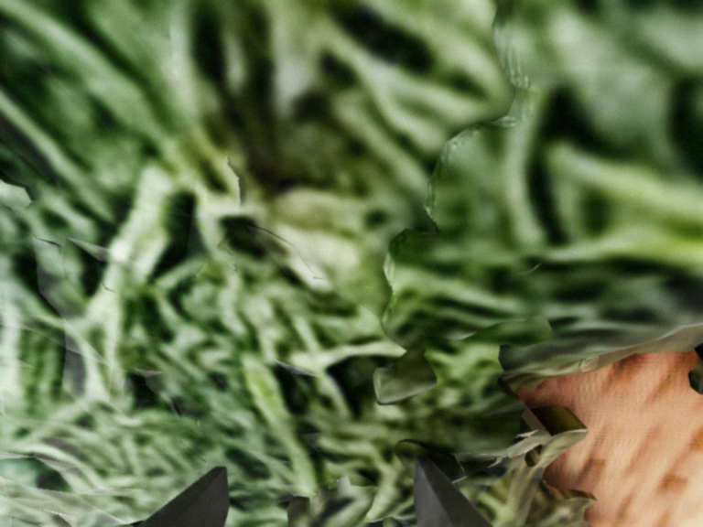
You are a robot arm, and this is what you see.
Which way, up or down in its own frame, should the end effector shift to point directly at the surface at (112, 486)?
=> Down.
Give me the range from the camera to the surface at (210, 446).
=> Around 85 millimeters.
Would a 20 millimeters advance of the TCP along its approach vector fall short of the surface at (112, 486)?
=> Nope.
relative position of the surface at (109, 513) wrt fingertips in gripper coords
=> Left: 72 millimeters; down: 25 millimeters; forward: 11 millimeters.
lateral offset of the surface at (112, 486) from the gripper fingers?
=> Left: 67 millimeters.
